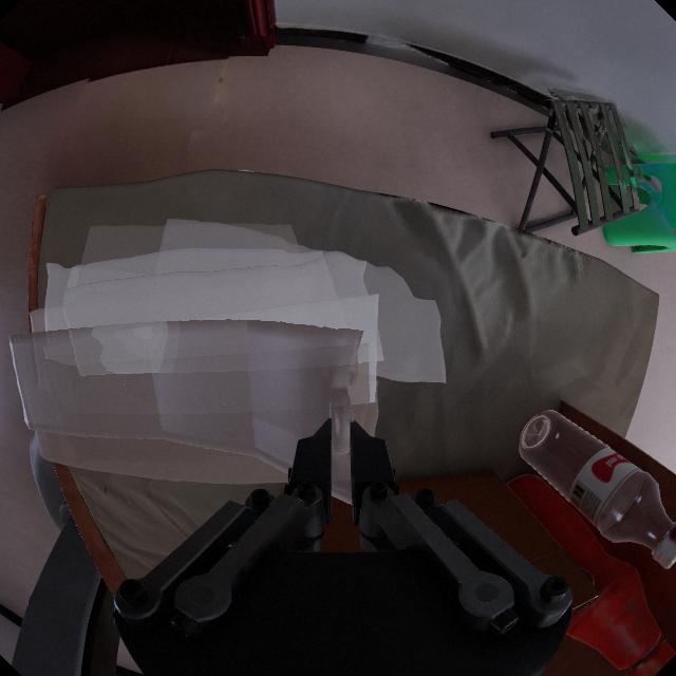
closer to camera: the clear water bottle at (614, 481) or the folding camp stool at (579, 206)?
The nearer one is the clear water bottle.
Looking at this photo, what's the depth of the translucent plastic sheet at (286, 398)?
Somewhere near 18.8 cm.
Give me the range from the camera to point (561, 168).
I'd estimate 72.9 cm.
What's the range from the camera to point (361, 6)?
I'd say 42.4 cm.
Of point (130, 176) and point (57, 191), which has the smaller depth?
Point (57, 191).
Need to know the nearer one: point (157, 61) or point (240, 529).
It looks like point (240, 529) is nearer.
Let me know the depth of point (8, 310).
63.5 cm or so.
